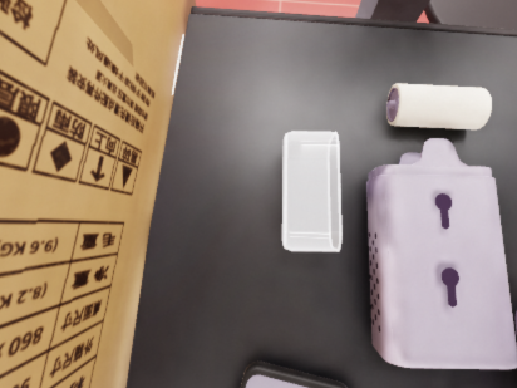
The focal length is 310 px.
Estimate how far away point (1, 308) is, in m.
0.103
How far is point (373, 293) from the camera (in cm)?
19.2
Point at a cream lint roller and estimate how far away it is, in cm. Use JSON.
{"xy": [404, 99], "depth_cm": 20.9}
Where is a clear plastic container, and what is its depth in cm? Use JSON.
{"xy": [304, 157], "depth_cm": 18.6}
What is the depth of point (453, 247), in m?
0.175
